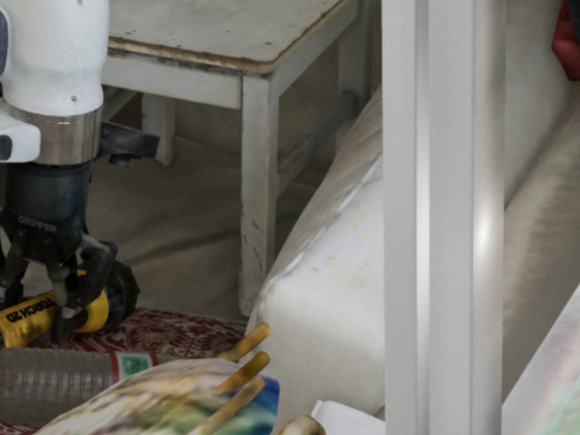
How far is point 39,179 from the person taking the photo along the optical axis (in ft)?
8.225

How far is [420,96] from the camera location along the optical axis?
132.3cm

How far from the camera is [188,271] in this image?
304.4cm

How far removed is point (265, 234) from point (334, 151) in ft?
1.374

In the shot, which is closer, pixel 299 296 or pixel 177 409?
pixel 177 409

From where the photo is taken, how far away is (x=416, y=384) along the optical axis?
1387 mm

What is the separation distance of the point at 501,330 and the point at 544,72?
1.206m

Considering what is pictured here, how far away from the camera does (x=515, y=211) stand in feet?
7.945

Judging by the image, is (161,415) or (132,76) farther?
(132,76)

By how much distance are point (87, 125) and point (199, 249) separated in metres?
0.600

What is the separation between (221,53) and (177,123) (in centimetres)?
52.8

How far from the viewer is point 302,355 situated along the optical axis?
2147 mm

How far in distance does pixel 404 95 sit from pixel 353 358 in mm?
833

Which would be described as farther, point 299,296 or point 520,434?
point 299,296

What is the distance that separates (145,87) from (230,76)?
99 mm

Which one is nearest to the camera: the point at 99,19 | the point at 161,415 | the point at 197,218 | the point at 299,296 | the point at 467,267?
the point at 467,267

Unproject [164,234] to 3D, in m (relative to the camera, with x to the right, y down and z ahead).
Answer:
(-0.137, 0.019, 3.114)

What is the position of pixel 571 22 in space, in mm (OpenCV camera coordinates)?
(262, -181, 2673)

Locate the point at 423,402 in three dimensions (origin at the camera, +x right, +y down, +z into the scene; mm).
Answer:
(65, 90, 1400)

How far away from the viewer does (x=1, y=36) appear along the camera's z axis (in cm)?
246.5

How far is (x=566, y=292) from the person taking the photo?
2.295 m

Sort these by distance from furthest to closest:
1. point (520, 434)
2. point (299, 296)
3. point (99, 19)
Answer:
point (99, 19)
point (299, 296)
point (520, 434)

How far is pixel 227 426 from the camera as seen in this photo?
1.944m
